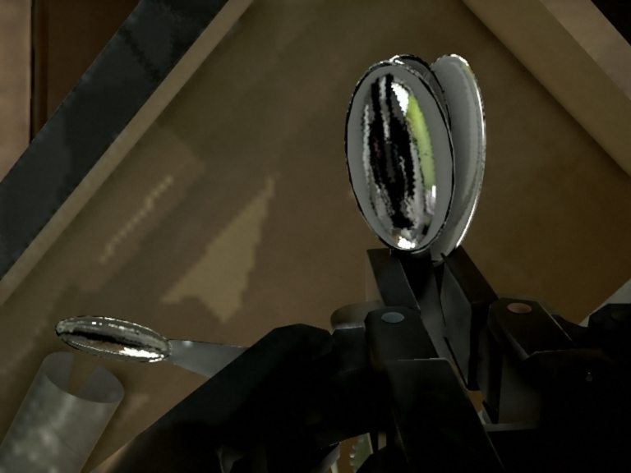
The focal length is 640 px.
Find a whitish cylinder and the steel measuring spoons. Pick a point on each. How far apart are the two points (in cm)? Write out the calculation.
Whitish cylinder: at (27, 447), depth ~ 34.9 cm
Steel measuring spoons: at (427, 154), depth ~ 15.3 cm
Offset across the image ~ 22.8 cm
Depth offset = 34.9 - 15.3 = 19.6 cm
Straight-line distance = sqrt(offset across the image**2 + depth offset**2) = sqrt(22.8**2 + 19.6**2) = 30.1 cm
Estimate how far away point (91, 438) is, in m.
0.354
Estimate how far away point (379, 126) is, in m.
0.152
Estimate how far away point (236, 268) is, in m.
0.356
